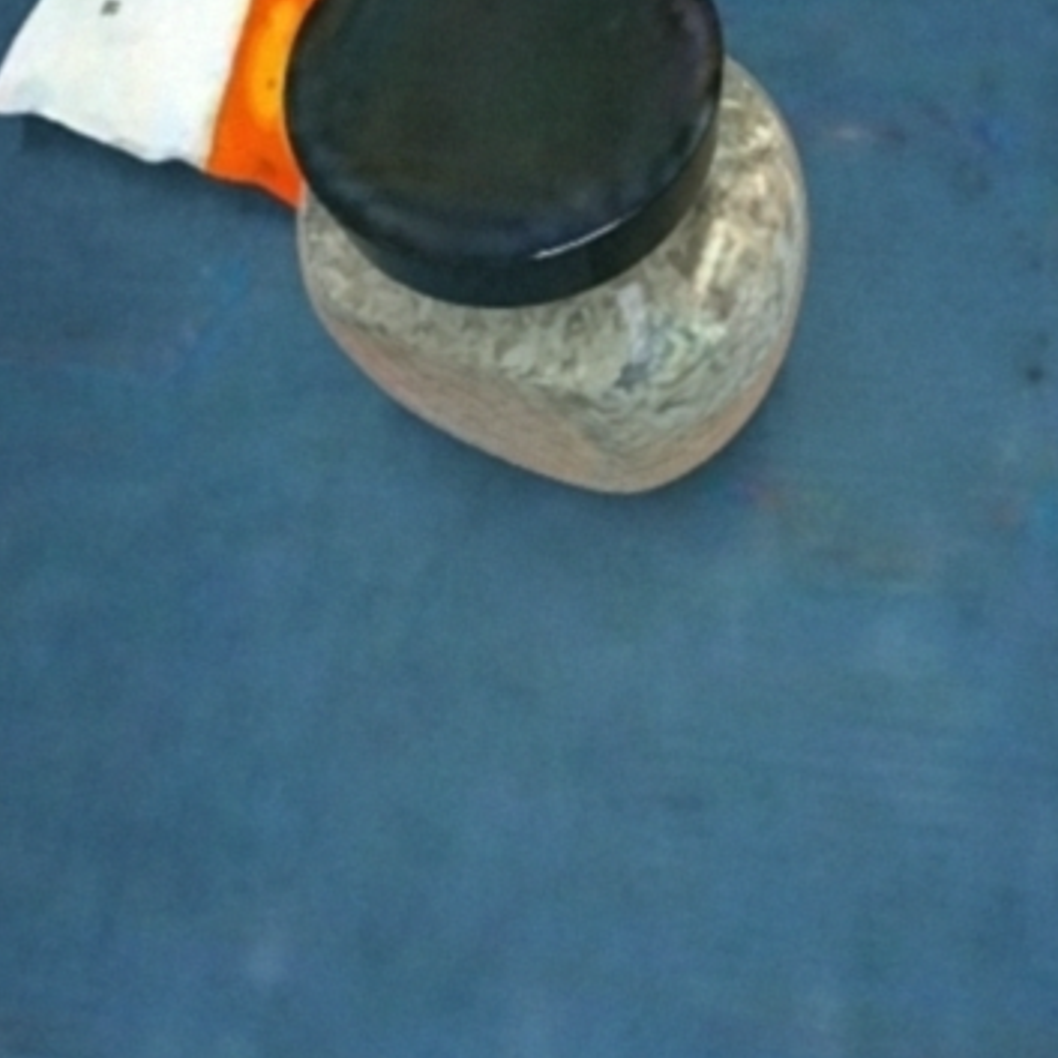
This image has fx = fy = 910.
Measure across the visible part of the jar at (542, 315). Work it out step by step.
Physical span ~ 8.7 cm
Opposite edges: (361, 368), (805, 239)
Span in pixels = sqrt((805 - 361)**2 + (368 - 239)**2) = 462 px
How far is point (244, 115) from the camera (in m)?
0.231
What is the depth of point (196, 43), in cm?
23.1
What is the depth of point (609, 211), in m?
0.123
